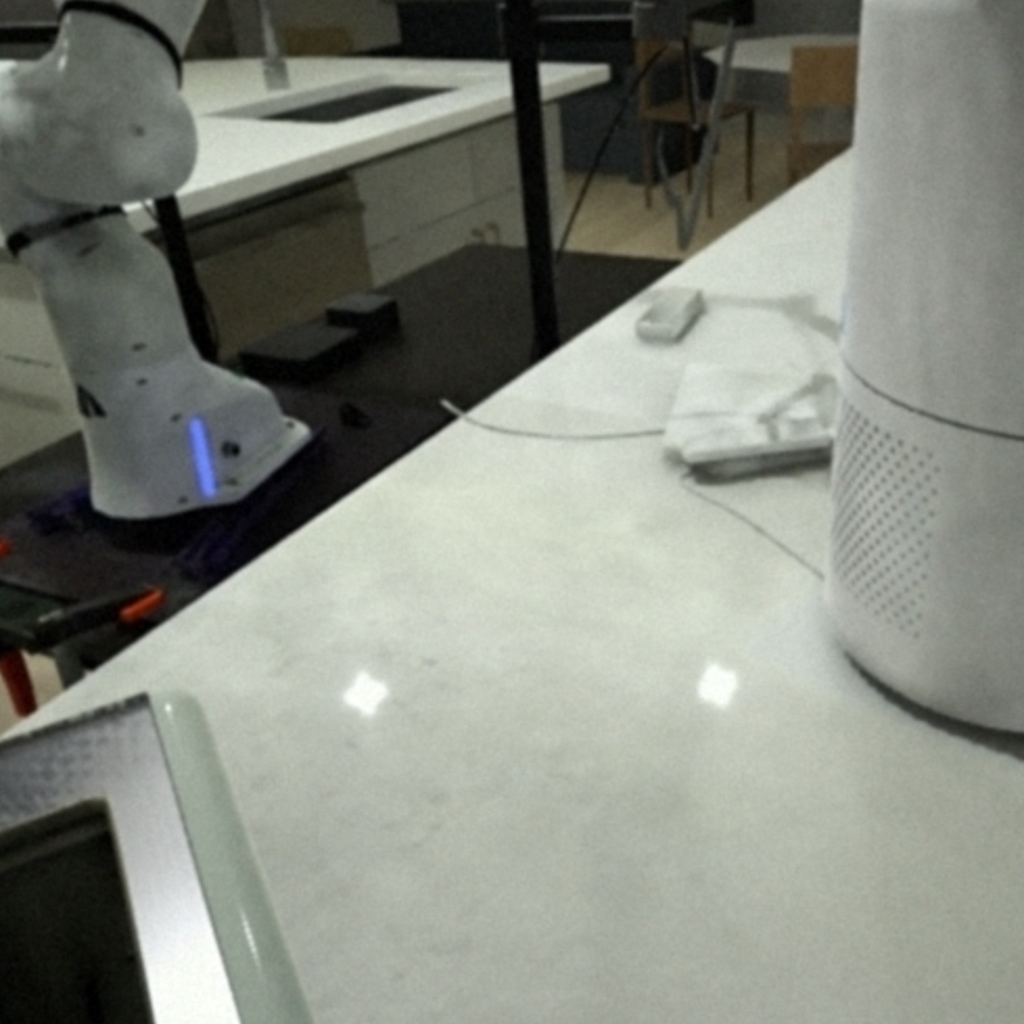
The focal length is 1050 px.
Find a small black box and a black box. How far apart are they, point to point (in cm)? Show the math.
Small black box: at (381, 327), depth ≈ 150.9 cm
Black box: at (304, 364), depth ≈ 137.0 cm
Gap in the image plane ≈ 10.1 cm
Depth gap = 150.9 − 137.0 = 13.9 cm
Distance = √(gap in the image plane² + depth gap²) = √(10.1² + 13.9²) = 17.2 cm
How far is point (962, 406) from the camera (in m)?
0.47
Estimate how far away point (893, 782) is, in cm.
52.6
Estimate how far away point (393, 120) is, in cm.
222.2
